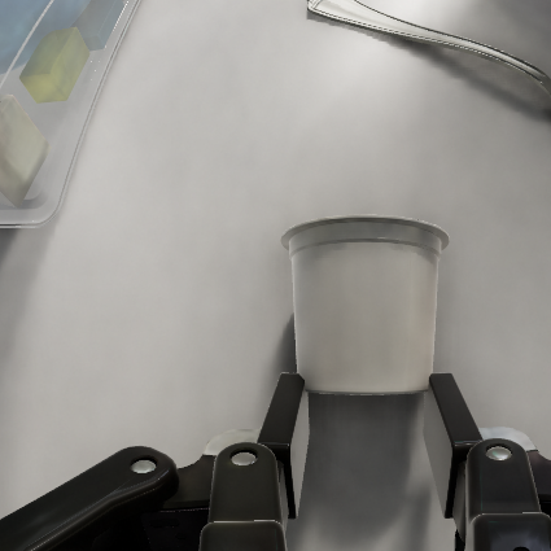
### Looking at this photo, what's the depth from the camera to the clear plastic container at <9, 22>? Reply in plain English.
As far as I can tell, the clear plastic container at <9, 22> is 12.3 centimetres from the camera.

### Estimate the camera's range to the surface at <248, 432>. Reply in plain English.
The range from the camera to the surface at <248, 432> is 10.0 centimetres.

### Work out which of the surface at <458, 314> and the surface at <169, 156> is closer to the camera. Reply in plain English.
In the depth comparison of the surface at <458, 314> and the surface at <169, 156>, the closer one is the surface at <458, 314>.

